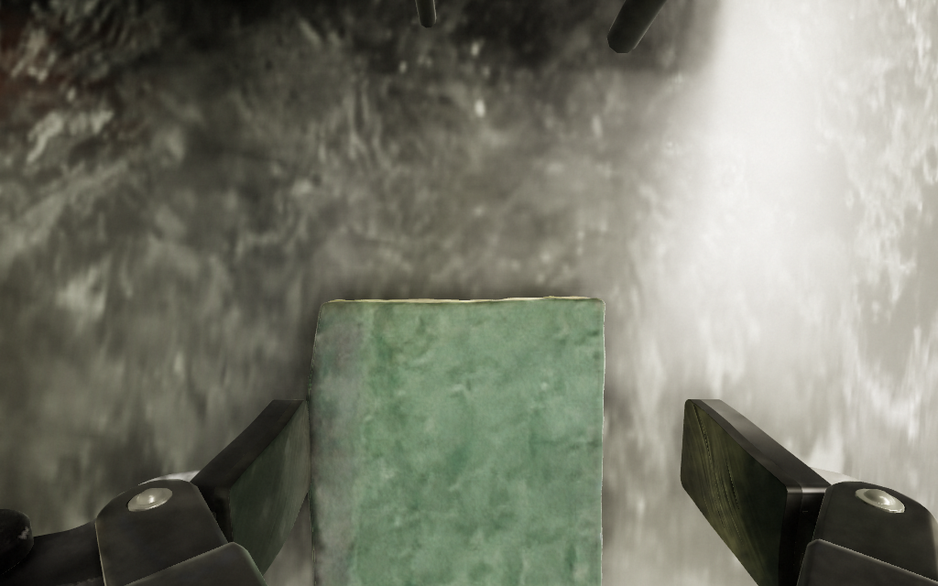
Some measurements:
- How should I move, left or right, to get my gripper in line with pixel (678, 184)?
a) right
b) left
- a
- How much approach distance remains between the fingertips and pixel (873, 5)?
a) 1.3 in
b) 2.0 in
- a
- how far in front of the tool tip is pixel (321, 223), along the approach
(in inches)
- 0.8 in
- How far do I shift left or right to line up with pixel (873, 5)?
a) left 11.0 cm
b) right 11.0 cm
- b
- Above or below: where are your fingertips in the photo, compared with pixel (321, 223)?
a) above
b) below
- b
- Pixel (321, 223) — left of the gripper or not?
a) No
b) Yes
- b
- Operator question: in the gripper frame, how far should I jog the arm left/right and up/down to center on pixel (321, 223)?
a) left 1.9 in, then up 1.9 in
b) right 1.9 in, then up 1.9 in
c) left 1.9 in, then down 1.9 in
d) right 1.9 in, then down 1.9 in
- a
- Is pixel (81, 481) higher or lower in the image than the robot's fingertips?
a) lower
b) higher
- a
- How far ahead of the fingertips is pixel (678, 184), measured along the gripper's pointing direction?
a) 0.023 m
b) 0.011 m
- a
